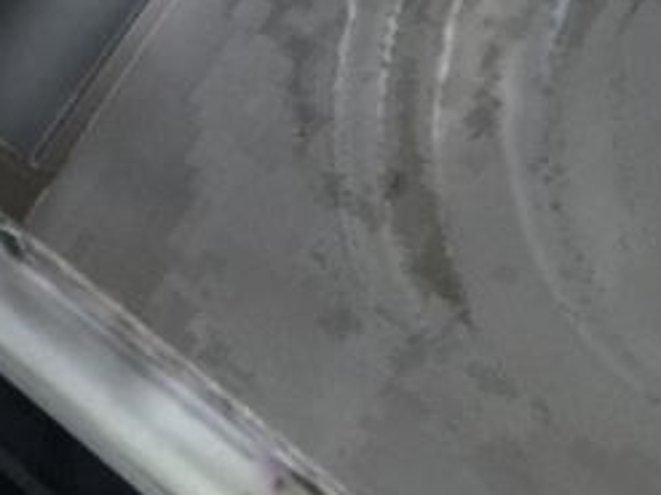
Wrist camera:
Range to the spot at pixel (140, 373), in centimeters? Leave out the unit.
51

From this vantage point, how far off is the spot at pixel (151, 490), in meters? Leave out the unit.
0.49

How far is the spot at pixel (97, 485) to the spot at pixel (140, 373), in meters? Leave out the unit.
0.04

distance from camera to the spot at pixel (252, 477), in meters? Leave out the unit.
0.49

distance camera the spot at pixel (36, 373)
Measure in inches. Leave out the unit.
21

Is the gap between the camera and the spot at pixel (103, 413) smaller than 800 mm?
Yep

